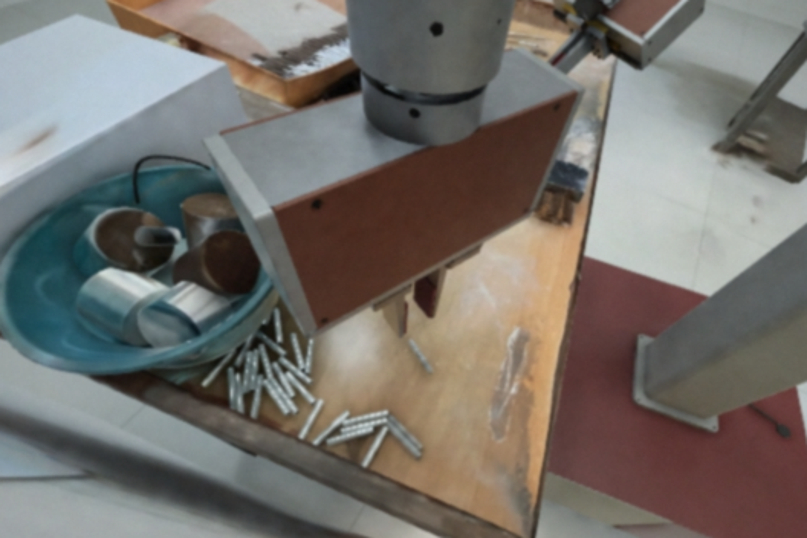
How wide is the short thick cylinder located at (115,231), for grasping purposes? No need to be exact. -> 4cm
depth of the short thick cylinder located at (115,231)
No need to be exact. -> 25cm
